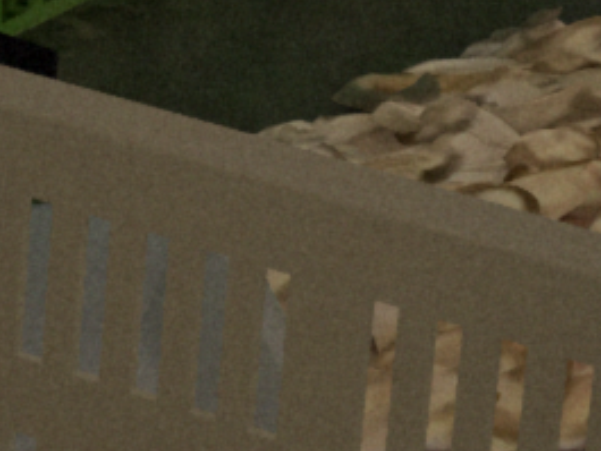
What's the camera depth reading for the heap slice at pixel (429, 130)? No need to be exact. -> 4 feet
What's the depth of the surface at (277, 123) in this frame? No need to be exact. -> 4 feet
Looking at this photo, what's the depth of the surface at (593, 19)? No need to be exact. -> 4 feet
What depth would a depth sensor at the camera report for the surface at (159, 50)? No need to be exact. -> 4 feet
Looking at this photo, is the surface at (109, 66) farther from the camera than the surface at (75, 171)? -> Yep
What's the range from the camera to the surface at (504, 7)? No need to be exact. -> 4 feet
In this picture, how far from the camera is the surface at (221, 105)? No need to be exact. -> 4 feet
